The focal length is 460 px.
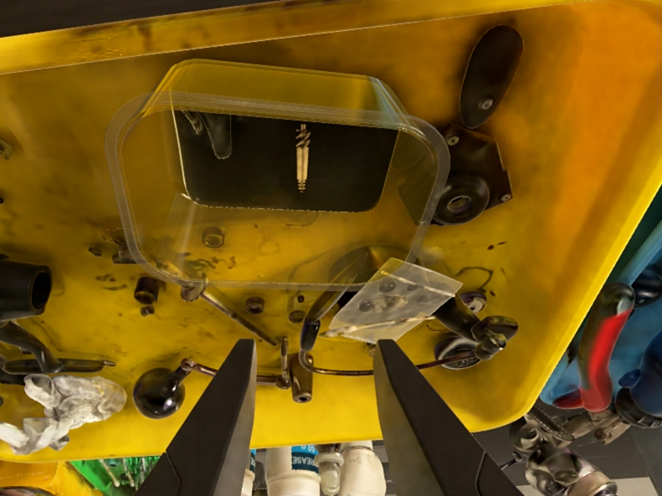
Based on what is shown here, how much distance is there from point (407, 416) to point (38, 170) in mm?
184

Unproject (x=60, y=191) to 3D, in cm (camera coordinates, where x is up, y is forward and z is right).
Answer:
(2.6, 19.8, -12.2)

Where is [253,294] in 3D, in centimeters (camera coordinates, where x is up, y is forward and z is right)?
(-2.7, 26.2, -4.5)

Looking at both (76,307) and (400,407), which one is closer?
(400,407)

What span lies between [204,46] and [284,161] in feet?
0.23

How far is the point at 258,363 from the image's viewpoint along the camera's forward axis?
31.7 cm

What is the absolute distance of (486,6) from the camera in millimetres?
119

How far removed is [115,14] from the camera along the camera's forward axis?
151 mm

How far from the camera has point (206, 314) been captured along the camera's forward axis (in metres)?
0.27

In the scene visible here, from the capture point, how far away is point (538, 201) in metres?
0.22

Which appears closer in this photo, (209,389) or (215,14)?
(209,389)

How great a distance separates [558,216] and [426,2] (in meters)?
0.13

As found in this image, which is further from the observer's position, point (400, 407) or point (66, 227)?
point (66, 227)

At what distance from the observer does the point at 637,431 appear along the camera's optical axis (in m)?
0.41

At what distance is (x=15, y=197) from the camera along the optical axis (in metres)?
0.20

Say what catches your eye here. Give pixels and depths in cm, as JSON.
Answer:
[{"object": "fishing reel", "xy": [581, 486], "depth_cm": 35.3}, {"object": "dark oval guard", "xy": [496, 53], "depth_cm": 16.3}, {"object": "clear plastic box", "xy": [227, 212], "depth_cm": 20.4}]

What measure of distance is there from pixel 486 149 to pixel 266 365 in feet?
0.68

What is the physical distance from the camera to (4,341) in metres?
0.24
